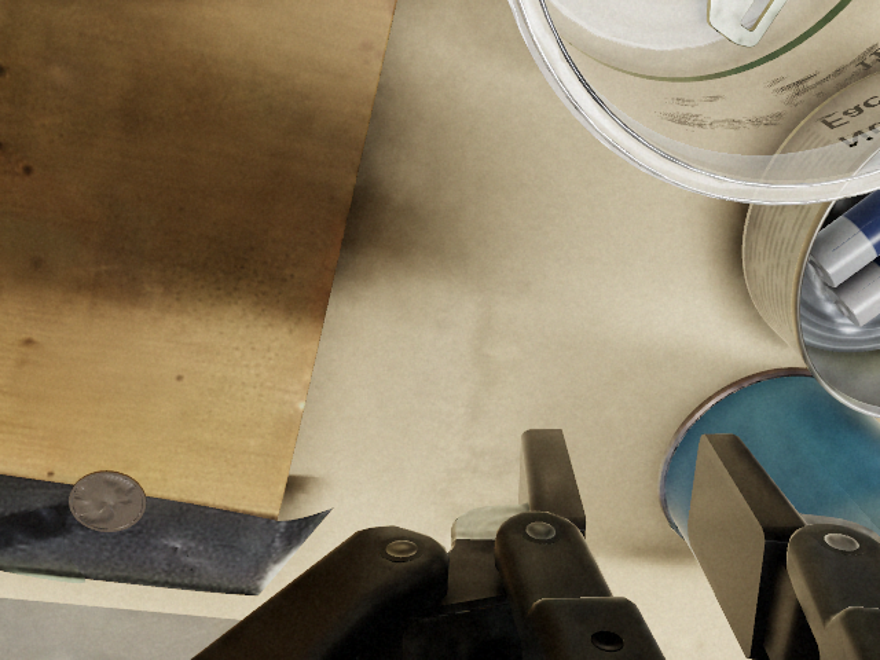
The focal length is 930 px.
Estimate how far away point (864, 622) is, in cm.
9.7
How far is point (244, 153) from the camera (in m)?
0.19
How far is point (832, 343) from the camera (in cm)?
26.6
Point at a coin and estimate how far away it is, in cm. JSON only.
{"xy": [127, 501], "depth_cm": 22.8}
